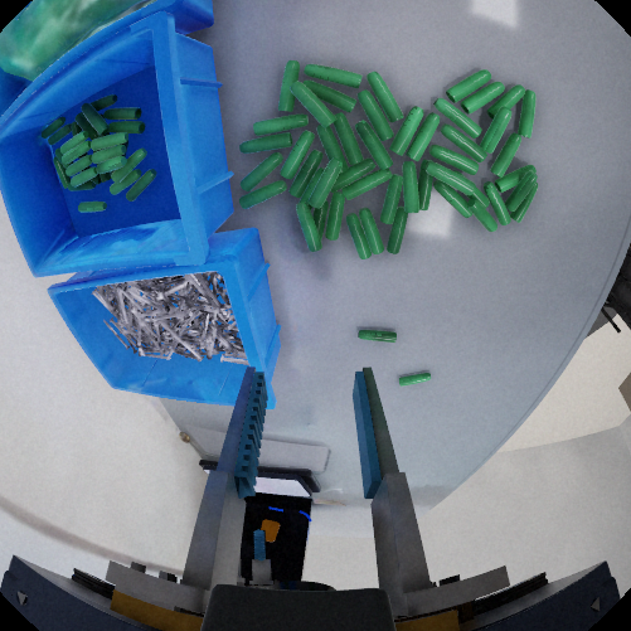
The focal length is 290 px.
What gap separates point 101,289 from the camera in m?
0.16

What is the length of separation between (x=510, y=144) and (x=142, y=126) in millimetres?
179

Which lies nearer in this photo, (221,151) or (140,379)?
(221,151)

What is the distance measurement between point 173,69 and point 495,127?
0.414 feet

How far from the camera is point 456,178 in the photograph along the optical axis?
0.10 meters

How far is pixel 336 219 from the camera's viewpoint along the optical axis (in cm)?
13.1

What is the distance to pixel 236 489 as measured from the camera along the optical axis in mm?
75

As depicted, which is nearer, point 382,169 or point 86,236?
point 382,169

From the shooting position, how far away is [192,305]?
0.16 meters

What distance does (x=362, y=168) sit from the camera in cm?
11.5

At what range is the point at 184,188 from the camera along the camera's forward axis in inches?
3.41

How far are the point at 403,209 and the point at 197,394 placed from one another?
16.3cm

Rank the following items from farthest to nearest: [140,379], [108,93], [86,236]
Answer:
[140,379] > [86,236] > [108,93]

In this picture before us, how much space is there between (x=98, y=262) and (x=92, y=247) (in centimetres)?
3.4

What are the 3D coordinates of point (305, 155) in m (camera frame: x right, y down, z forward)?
(-0.004, -0.071, 0.116)

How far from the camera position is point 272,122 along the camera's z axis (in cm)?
10.5

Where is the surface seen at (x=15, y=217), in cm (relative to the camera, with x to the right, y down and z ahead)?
(-17.8, -5.8, 9.8)
